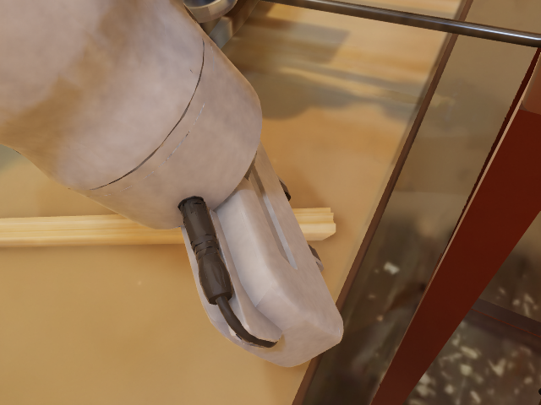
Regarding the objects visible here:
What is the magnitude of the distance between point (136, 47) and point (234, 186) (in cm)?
7.2

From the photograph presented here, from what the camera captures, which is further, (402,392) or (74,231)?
(402,392)

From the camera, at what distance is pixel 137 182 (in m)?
0.177

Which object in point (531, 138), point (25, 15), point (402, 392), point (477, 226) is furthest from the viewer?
point (402, 392)

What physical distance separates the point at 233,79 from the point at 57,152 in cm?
7.6

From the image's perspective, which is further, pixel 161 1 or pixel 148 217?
pixel 148 217

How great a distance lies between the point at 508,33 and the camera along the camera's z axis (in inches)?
12.12

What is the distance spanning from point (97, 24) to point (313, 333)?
0.483ft

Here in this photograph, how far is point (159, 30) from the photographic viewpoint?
0.531 ft

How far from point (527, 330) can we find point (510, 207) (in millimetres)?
844

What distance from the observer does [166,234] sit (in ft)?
1.106

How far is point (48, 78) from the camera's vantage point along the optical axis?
134mm

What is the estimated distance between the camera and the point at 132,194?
18.3 cm

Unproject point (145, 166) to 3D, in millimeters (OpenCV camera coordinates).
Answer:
(-46, -13, 172)

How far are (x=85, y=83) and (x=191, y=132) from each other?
0.043 metres

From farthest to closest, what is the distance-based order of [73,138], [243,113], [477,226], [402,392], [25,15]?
[402,392]
[477,226]
[243,113]
[73,138]
[25,15]

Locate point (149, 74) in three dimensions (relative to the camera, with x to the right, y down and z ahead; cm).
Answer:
(-4.1, -4.3, 15.8)

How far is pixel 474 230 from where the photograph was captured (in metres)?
0.301

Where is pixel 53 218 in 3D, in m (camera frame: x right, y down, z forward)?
(-0.169, 0.013, 0.366)

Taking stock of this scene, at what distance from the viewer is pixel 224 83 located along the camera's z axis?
18.7 cm

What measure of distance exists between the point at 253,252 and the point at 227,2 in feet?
0.718

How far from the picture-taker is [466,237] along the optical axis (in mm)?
310

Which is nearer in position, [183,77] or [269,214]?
[183,77]
